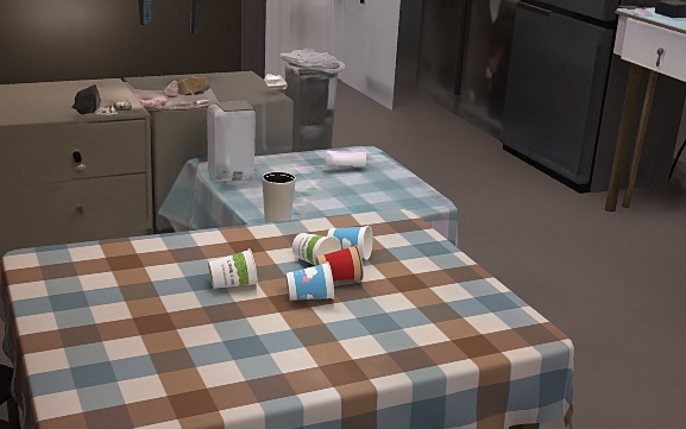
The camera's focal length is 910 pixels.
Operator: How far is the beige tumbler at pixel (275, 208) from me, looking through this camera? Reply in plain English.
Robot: The depth of the beige tumbler at pixel (275, 208) is 2.19 metres.
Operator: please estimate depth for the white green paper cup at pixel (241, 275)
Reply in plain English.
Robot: The camera is separated from the white green paper cup at pixel (241, 275) by 1.73 metres.
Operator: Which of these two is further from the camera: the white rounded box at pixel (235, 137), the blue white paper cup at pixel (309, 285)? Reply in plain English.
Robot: Given the white rounded box at pixel (235, 137) and the blue white paper cup at pixel (309, 285), the farther one from the lens is the white rounded box.
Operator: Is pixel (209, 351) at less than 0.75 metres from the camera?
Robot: No
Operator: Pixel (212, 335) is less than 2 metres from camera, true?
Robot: Yes
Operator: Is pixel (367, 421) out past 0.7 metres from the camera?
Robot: Yes
